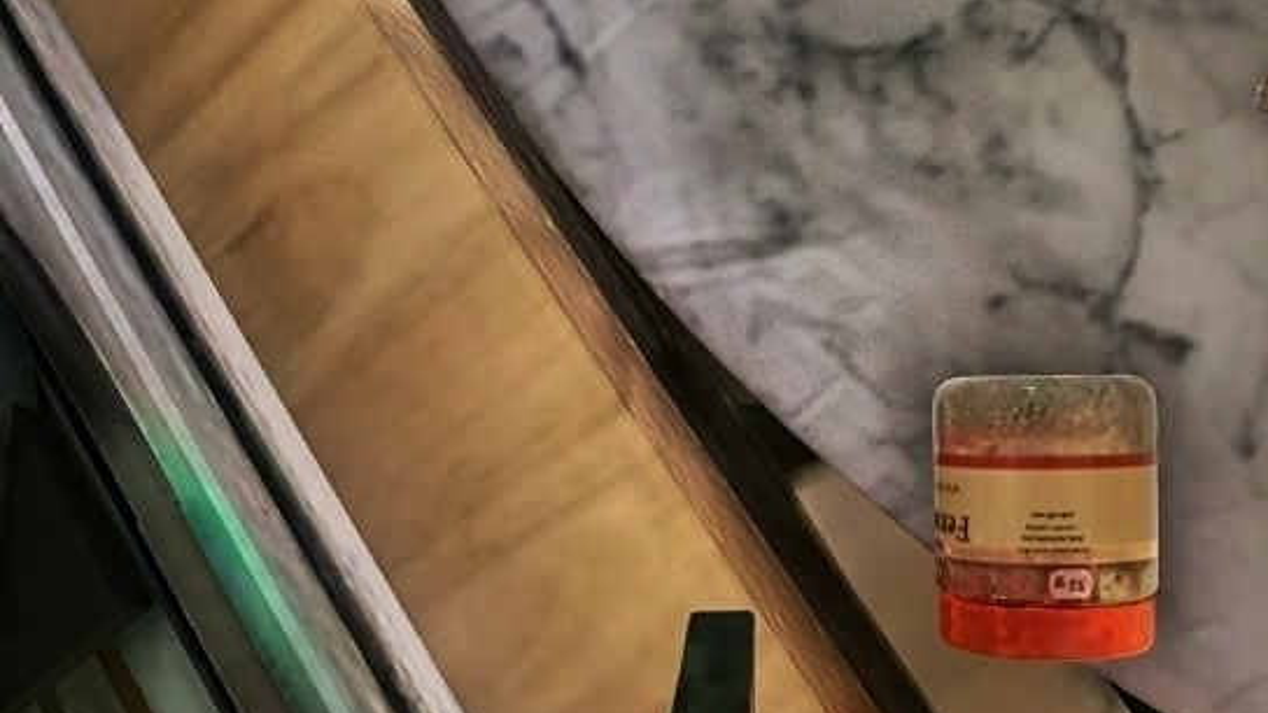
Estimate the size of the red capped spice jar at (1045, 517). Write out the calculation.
Physical size ≈ 4.4 cm
Opposite edges: (1045, 375), (1045, 607)
Size in pixels = 607 - 375 = 232 px
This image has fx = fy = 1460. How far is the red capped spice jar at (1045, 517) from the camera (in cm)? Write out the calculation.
Distance from the camera = focal length · physical size / size in pixels = 1460 · 4.4 / 232 = 27.7 cm
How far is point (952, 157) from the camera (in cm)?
33.2
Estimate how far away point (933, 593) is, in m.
1.089
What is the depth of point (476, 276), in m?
0.313
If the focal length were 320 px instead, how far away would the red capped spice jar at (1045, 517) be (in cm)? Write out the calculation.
Distance from the camera = focal length · physical size / size in pixels = 320 · 4.4 / 232 = 6.1 cm
